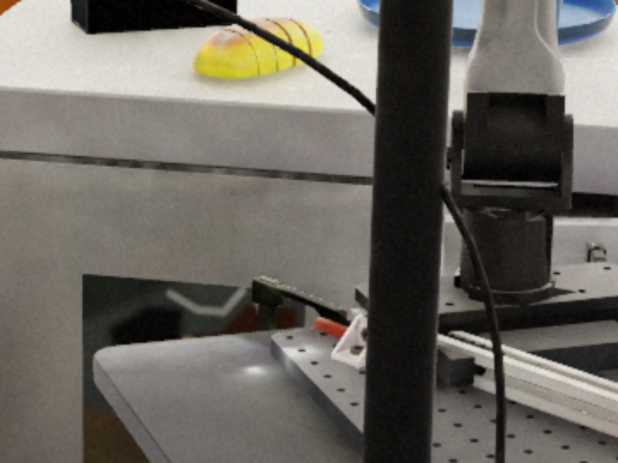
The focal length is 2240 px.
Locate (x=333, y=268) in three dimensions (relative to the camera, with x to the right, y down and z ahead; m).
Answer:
(0.021, 0.031, 1.869)

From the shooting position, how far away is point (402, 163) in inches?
39.78

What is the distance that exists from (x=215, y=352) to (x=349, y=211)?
0.303 meters

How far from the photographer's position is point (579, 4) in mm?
2186

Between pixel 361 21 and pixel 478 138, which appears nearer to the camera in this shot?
pixel 478 138

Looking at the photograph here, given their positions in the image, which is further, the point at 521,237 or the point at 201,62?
the point at 201,62

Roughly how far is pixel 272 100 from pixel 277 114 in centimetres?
1.5

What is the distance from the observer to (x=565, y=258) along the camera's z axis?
176.6cm

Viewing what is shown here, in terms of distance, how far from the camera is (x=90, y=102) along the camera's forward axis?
185.6 centimetres

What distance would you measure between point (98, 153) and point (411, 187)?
88.5 cm

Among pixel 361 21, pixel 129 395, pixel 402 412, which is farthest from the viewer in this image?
pixel 361 21

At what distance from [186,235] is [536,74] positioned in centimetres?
45.8

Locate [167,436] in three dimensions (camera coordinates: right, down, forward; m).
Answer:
(-0.091, 0.132, 1.439)

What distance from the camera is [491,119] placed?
152.8 centimetres

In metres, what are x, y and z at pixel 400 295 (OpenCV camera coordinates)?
(0.042, 0.029, 1.030)

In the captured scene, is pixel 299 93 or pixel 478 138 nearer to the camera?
pixel 478 138

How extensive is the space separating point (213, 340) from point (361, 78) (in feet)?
1.290

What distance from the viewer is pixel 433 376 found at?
105.2 centimetres

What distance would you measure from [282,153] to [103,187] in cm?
15.8

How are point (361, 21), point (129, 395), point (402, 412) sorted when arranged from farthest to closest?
point (361, 21) > point (129, 395) > point (402, 412)

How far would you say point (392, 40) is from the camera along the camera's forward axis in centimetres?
99.6

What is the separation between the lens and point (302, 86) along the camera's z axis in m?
1.887

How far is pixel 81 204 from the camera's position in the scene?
1.889 m
